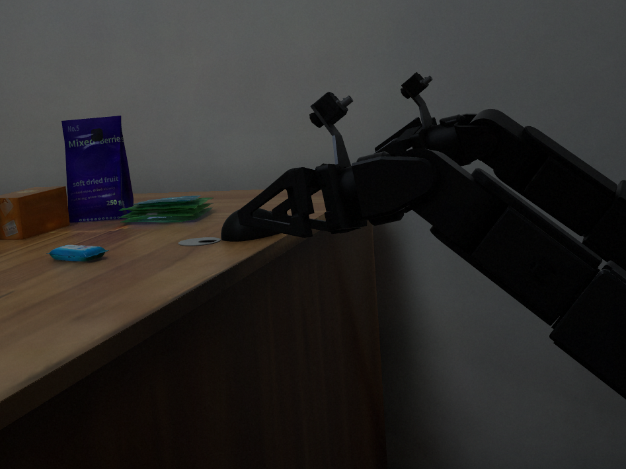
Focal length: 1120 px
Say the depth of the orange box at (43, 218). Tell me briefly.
Estimated at 2.03 m.
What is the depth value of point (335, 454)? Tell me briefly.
Maybe 2.08 m.
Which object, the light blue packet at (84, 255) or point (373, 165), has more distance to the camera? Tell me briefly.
The light blue packet at (84, 255) is further.
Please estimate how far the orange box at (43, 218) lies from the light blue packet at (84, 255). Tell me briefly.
~0.37 m
